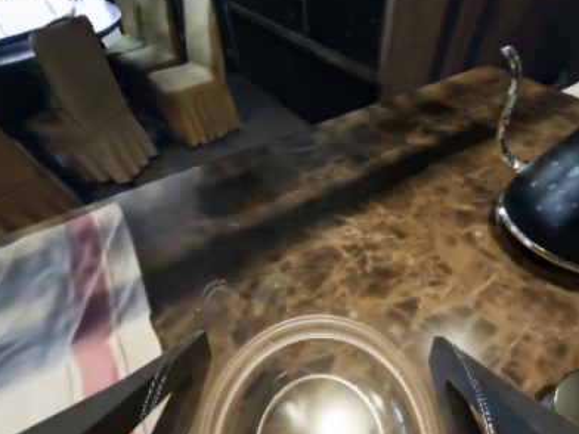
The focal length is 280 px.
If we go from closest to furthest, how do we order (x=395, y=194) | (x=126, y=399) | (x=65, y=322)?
(x=126, y=399), (x=65, y=322), (x=395, y=194)

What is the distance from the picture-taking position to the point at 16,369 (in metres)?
0.274

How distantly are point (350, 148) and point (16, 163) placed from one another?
5.646ft

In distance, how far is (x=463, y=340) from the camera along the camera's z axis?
231 millimetres

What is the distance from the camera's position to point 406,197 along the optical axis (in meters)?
0.375

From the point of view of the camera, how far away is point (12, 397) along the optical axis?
0.841 feet

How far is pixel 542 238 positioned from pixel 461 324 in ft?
0.398

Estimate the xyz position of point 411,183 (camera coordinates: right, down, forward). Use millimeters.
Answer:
(187, -43, 393)

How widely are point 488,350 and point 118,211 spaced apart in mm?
469

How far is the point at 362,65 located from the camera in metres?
1.733

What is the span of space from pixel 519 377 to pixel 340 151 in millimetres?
376

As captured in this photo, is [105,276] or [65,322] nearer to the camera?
[65,322]

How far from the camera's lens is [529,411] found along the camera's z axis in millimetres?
49

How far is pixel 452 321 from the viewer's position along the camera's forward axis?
0.803ft

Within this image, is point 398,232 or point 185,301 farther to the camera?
point 398,232

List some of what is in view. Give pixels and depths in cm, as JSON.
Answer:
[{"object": "black kettle", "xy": [557, 217], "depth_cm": 23.5}]

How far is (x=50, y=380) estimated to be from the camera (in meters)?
0.263

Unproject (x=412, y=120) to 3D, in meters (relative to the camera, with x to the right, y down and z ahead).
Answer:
(0.241, -0.171, 0.514)
